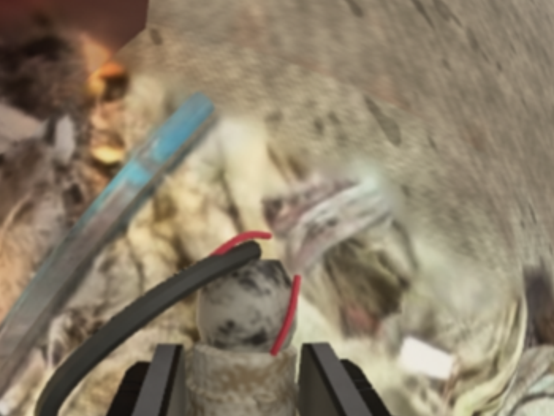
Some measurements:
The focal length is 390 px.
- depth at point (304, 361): 10 centimetres
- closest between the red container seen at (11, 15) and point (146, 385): point (146, 385)
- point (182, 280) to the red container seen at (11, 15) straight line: 12 centimetres
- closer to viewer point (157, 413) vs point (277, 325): point (157, 413)
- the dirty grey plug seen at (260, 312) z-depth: 9 centimetres
